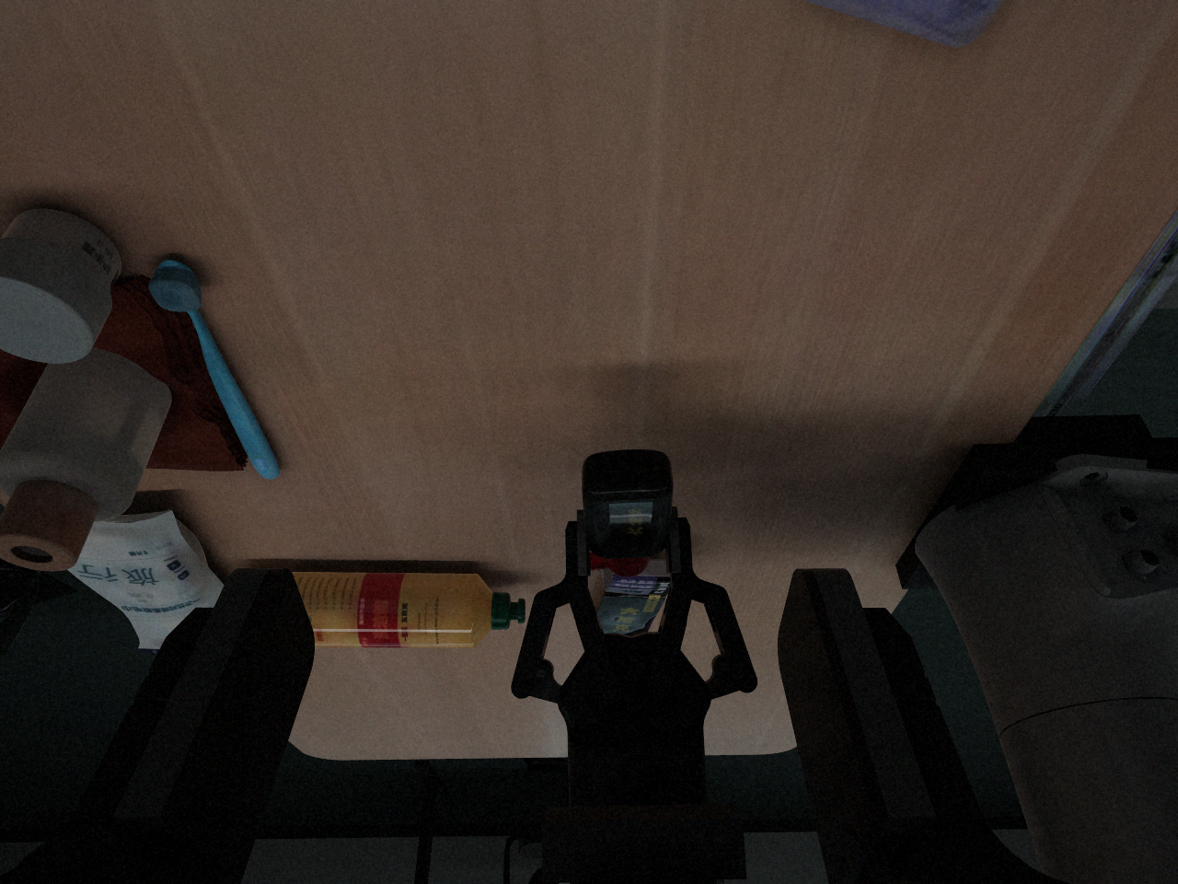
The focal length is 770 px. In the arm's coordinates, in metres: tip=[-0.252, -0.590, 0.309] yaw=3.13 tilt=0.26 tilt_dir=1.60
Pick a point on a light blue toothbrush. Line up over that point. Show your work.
Light blue toothbrush: pixel (172, 276)
Where the gripper would land: above the picture
Gap right in the picture ≈ -0.187 m
Gap up in the picture ≈ -0.137 m
Picture right, in the arm's axes = (cos(yaw), sin(yaw)) = (cos(3.13), sin(3.13)) = (-1.000, 0.012)
Picture up, in the arm's axes = (-sin(yaw), cos(yaw)) = (-0.012, -1.000)
Move = gap right × picture right + gap up × picture up = -0.187 × (-1.000, 0.012) + (-0.137) × (-0.012, -1.000) = (0.189, 0.135) m
Goal = tip + move = (-0.252, -0.590) + (0.189, 0.135) = (-0.063, -0.455) m
Distance to move = √(0.189² + 0.135²) = 0.232 m
Lined up already (within 0.02 m)? 0.232 ≥ 0.02, so no
